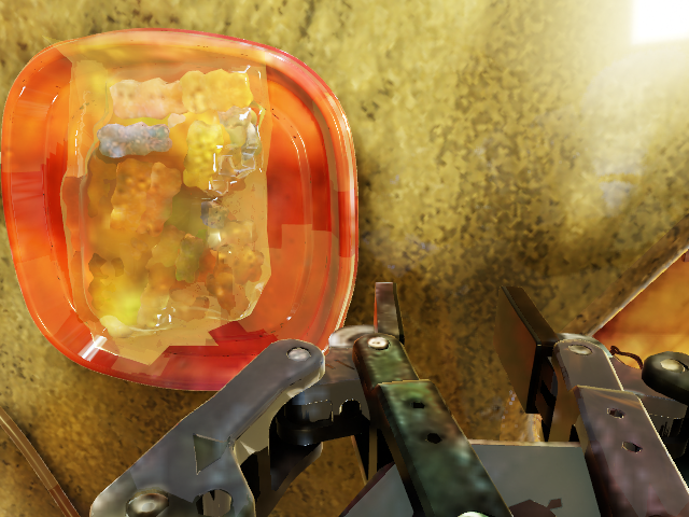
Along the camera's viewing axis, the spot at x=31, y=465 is 28 centimetres out.
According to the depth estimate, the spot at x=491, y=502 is 7 centimetres from the camera.
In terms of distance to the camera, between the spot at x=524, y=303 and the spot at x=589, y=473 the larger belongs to the spot at x=524, y=303.
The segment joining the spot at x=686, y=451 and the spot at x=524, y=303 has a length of 5 centimetres.
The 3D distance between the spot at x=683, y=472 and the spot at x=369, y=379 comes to 7 centimetres.
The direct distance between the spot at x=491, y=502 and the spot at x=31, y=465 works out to 29 centimetres.
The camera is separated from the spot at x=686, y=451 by 12 centimetres.
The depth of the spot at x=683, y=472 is 12 centimetres.
